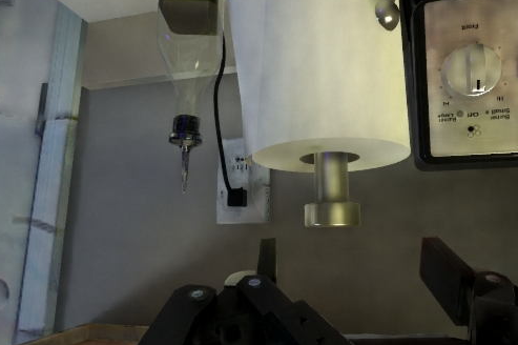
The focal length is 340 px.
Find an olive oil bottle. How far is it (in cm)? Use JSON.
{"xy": [180, 1], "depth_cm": 31.9}
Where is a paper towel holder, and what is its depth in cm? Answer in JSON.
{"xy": [333, 189], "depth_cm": 21.0}
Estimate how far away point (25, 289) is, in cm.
51.1
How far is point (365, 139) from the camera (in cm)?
18.0
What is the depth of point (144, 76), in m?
0.513
